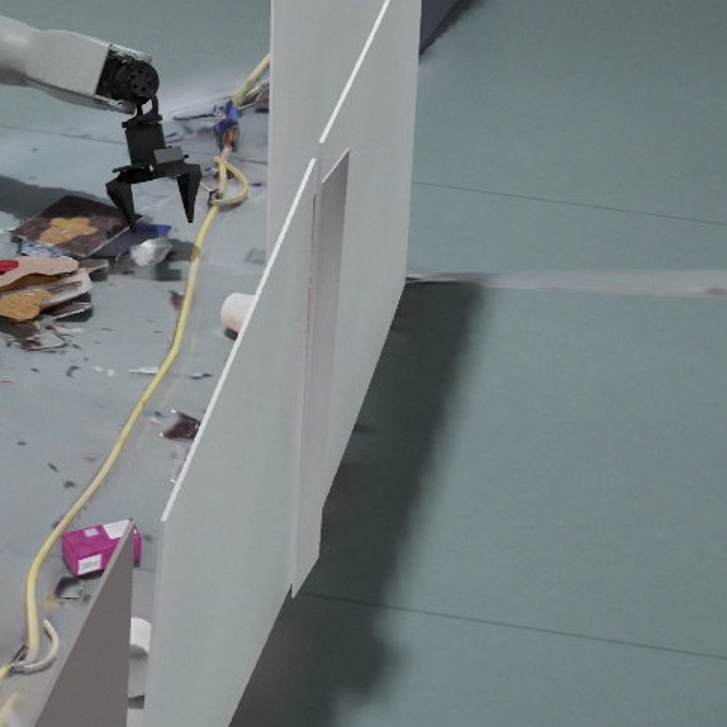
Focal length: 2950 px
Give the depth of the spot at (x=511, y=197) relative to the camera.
About 15.6 ft.
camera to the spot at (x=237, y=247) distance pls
About 14.9 ft.
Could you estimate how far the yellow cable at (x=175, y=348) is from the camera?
About 13.9 ft.
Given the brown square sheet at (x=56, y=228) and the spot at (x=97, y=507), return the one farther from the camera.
The brown square sheet at (x=56, y=228).
